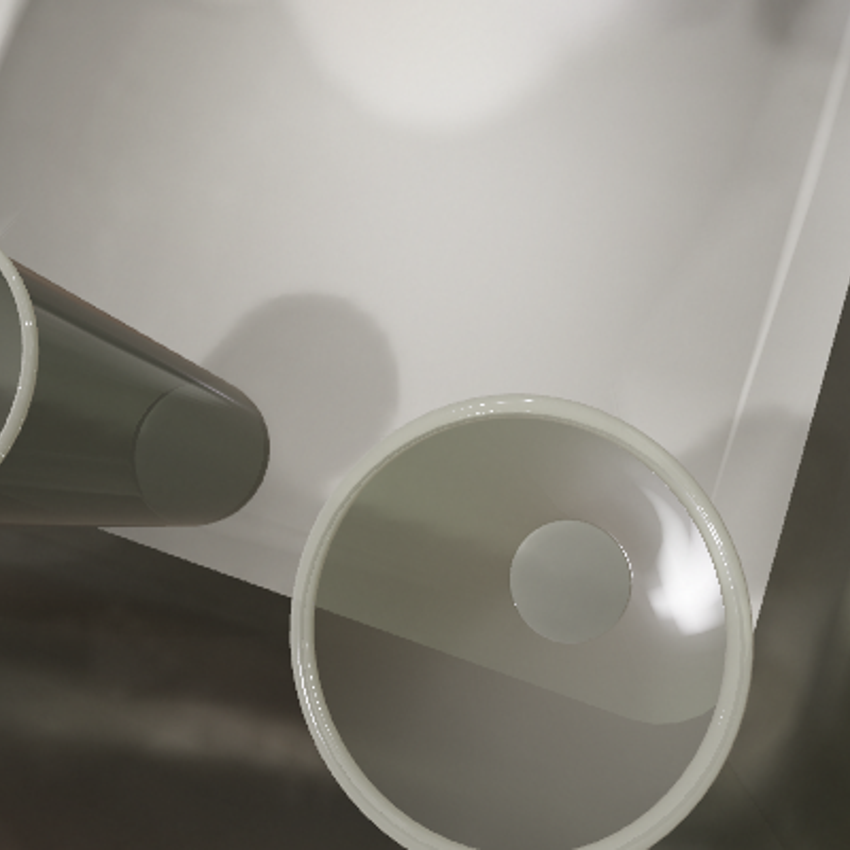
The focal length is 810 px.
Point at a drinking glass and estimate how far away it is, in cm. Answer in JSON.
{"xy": [54, 428], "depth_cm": 17.0}
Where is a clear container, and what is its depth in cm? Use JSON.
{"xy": [498, 710], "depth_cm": 15.2}
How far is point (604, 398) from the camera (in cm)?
27.5
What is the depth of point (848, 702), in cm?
17.9
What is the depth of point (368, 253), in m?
0.298
